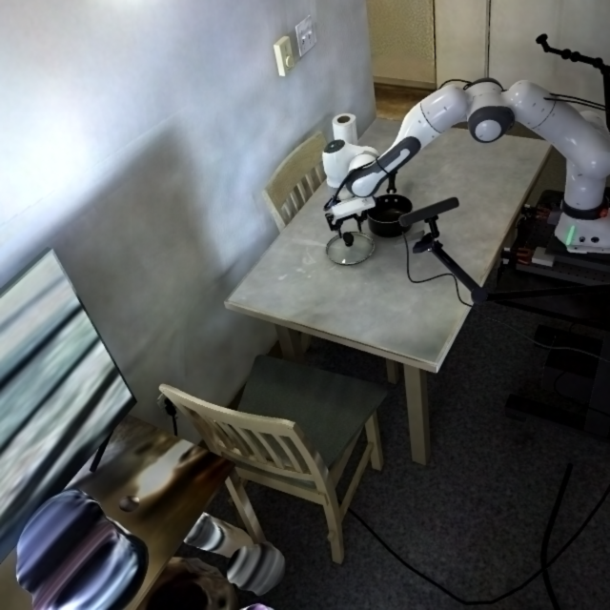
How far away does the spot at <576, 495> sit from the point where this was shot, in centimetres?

about 241 centimeters

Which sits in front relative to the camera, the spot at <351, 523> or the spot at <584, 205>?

the spot at <584, 205>

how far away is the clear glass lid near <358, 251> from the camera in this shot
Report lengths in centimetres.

about 233 centimeters

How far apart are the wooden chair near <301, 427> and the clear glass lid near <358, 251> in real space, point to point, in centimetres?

about 62 centimeters

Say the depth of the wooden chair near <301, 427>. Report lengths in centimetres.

about 224 centimeters

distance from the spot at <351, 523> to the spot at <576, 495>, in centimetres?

about 80 centimeters

